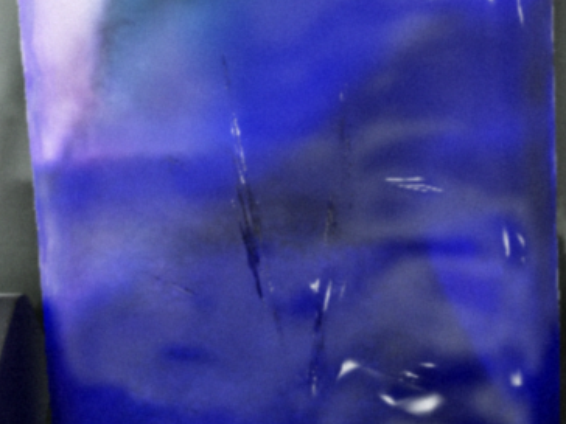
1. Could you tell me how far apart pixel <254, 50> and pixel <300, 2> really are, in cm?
~0.8 cm.
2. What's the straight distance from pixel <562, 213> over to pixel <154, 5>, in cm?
~7.6 cm.
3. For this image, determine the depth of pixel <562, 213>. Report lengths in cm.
~13.4 cm.
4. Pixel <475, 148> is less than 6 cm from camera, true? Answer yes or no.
No.
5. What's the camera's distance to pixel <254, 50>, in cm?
~10.0 cm.
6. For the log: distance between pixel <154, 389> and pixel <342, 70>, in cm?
~4.9 cm.
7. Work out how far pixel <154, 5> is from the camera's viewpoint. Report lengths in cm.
~10.0 cm.
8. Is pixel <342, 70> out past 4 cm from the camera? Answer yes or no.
Yes.
